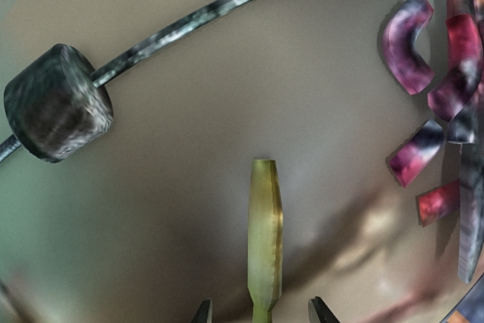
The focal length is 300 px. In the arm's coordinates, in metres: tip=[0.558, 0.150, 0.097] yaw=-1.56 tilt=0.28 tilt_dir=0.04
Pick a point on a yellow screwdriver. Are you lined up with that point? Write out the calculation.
Yellow screwdriver: pixel (262, 221)
Spot straight below the gripper: (259, 290)
Gap right in the picture: about 0.000 m
Gap up in the picture: about 0.028 m
Picture right, in the arm's axes = (cos(yaw), sin(yaw)) = (cos(-1.56), sin(-1.56)) = (0.011, -1.000)
Picture up, in the arm's axes = (-sin(yaw), cos(yaw)) = (1.000, 0.011)
Move = gap right * picture right + gap up * picture up = 0.000 * (0.011, -1.000) + 0.028 * (1.000, 0.011) = (0.028, 0.000) m
Goal = tip + move = (0.558, 0.150) + (0.028, 0.000) = (0.586, 0.150) m
Distance to move = sqrt(0.028^2 + 0.000^2) = 0.028 m
Lined up (within 0.02 m)? 0.028 >= 0.02, so no
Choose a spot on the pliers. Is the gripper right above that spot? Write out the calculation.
Pliers: pixel (471, 22)
Spot straight below the gripper: (259, 290)
Gap right in the picture: about 0.083 m
Gap up in the picture: about 0.101 m
Picture right, in the arm's axes = (cos(yaw), sin(yaw)) = (cos(-1.56), sin(-1.56)) = (0.011, -1.000)
Picture up, in the arm's axes = (-sin(yaw), cos(yaw)) = (1.000, 0.011)
Move = gap right * picture right + gap up * picture up = 0.083 * (0.011, -1.000) + 0.101 * (1.000, 0.011) = (0.102, -0.082) m
Goal = tip + move = (0.558, 0.150) + (0.102, -0.082) = (0.660, 0.068) m
Distance to move = sqrt(0.102^2 + (-0.082)^2) = 0.131 m
Lined up (within 0.02 m)? 0.131 >= 0.02, so no
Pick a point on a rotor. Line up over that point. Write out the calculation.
Rotor: pixel (62, 114)
Spot straight below the gripper: (259, 290)
Gap right in the picture: about -0.061 m
Gap up in the picture: about 0.063 m
Picture right, in the arm's axes = (cos(yaw), sin(yaw)) = (cos(-1.56), sin(-1.56)) = (0.011, -1.000)
Picture up, in the arm's axes = (-sin(yaw), cos(yaw)) = (1.000, 0.011)
Move = gap right * picture right + gap up * picture up = -0.061 * (0.011, -1.000) + 0.063 * (1.000, 0.011) = (0.062, 0.062) m
Goal = tip + move = (0.558, 0.150) + (0.062, 0.062) = (0.620, 0.212) m
Distance to move = sqrt(0.062^2 + 0.062^2) = 0.088 m
Already lined up (within 0.02 m)? 0.088 >= 0.02, so no
